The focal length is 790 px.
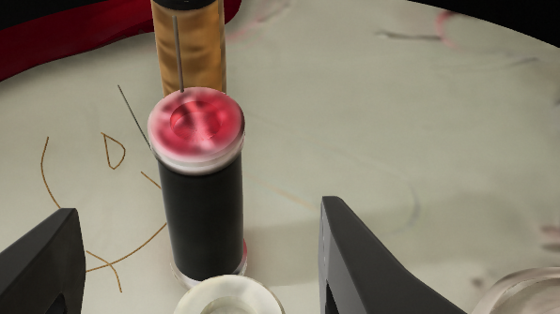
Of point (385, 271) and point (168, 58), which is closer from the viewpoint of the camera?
point (385, 271)

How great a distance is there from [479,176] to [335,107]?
46 mm

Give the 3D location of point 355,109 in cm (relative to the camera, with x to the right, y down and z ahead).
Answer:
(2.2, -1.4, 23.5)

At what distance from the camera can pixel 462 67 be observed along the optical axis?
24.6 centimetres

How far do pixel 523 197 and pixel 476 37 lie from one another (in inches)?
2.41

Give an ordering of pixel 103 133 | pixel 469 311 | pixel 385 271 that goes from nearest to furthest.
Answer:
pixel 385 271 → pixel 469 311 → pixel 103 133

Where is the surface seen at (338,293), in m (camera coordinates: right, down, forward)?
(0.008, 0.018, 0.108)

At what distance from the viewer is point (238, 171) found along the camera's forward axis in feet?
0.543

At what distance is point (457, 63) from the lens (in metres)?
0.247

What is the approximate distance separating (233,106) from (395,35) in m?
0.109

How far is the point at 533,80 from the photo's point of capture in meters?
0.244

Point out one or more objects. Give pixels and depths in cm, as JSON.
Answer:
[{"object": "small black thread spool", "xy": [202, 132], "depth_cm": 15.9}, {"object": "white elastic ribbon", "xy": [530, 278], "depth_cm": 19.6}]

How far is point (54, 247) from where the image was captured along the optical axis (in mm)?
117

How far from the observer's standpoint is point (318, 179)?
22.0 centimetres

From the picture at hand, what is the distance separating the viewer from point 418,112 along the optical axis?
0.235 m

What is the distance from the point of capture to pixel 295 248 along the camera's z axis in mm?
206

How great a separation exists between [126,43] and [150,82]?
0.019 meters

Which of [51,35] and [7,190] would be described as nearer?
[7,190]
